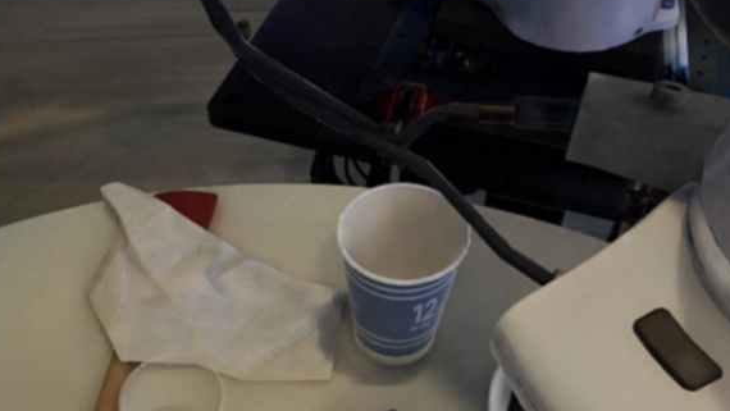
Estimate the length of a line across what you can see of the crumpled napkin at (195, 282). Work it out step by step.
Actual size ≈ 19.8 cm
Opposite edges: (98, 267), (341, 306)
Apparent size = √((341 - 98)² + (306 - 267)²) = 246 px
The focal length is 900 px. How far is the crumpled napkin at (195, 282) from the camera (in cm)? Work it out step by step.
Distance = focal length · actual size / apparent size = 900 · 19.8 / 246 = 72.4 cm
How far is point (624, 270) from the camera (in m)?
0.23
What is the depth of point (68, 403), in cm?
66.8
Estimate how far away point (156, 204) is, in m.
0.77
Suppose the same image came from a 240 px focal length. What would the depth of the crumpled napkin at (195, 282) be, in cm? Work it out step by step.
Distance = focal length · actual size / apparent size = 240 · 19.8 / 246 = 19.3 cm
